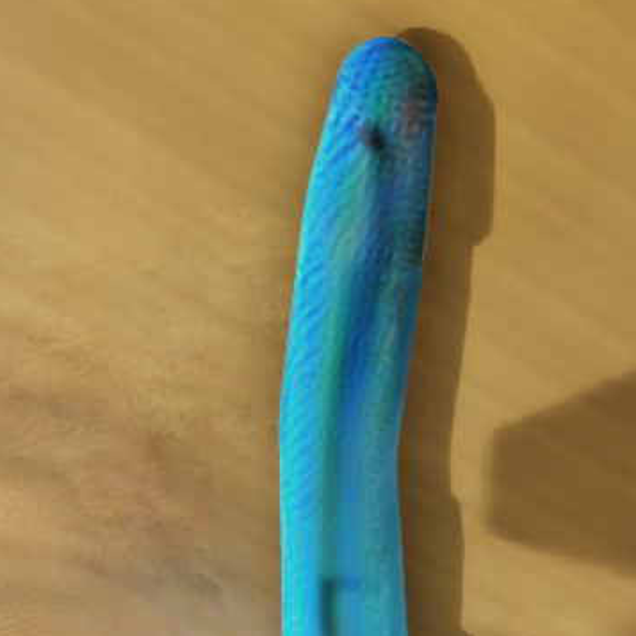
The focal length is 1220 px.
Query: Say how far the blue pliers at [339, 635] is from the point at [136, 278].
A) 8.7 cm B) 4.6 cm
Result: B) 4.6 cm
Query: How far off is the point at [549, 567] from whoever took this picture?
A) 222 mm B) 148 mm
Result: B) 148 mm
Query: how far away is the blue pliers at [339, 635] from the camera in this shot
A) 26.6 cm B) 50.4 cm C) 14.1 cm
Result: C) 14.1 cm
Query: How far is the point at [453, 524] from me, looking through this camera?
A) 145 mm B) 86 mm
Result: A) 145 mm
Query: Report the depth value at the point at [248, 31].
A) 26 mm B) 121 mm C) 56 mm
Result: B) 121 mm
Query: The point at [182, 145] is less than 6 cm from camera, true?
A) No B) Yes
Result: A) No
